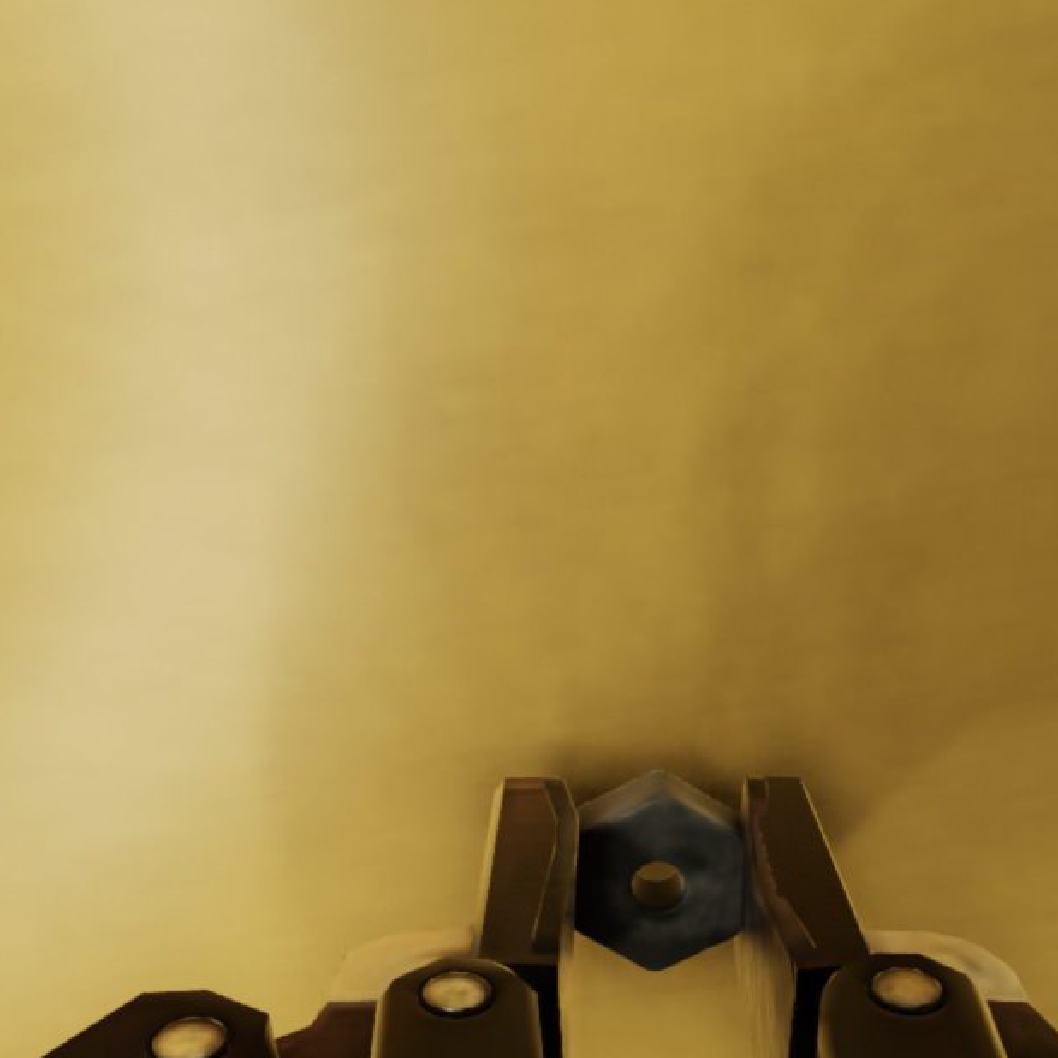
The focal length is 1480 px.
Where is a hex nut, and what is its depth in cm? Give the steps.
Pixel: (677, 838)
Opposite edges: (657, 970), (660, 770)
Span in pixels = √((660 - 657)² + (970 - 770)²) = 200 px
True span ≈ 2.1 cm
Distance from the camera = focal length × true span / span in pixels = 1480 × 2.1 / 200 = 15.5 cm
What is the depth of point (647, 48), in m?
0.14
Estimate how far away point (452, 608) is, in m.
0.16
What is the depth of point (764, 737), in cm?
16.2
